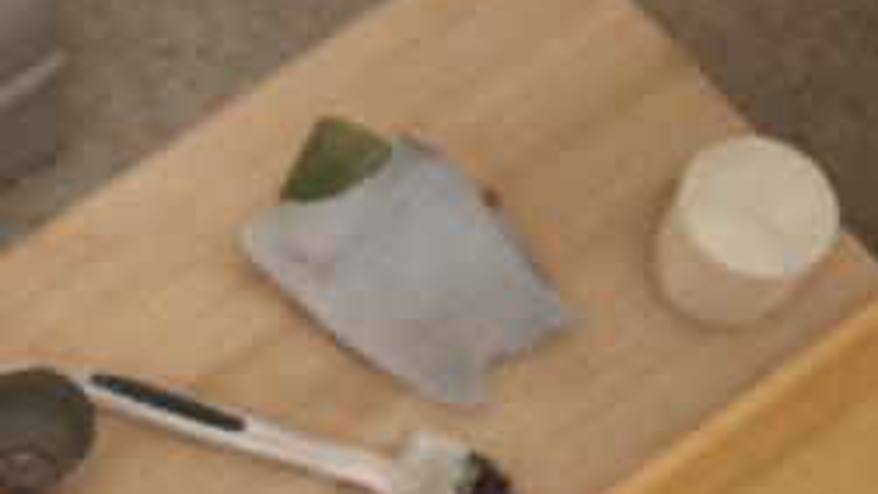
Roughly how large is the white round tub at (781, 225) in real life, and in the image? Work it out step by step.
Physical span ≈ 11.4 cm
Edge pixels: (701, 321), (788, 147)
Span in pixels = sqrt((788 - 701)^2 + (321 - 147)^2) = 195 px
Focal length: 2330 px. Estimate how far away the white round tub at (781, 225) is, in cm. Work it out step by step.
Depth = focal length * physical span / span in pixels = 2330 * 11.4 / 195 = 136.2 cm
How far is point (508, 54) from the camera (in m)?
1.49
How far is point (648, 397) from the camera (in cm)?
141.8
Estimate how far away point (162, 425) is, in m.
1.39
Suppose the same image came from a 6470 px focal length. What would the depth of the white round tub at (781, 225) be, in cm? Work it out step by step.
Depth = focal length * physical span / span in pixels = 6470 * 11.4 / 195 = 378.2 cm
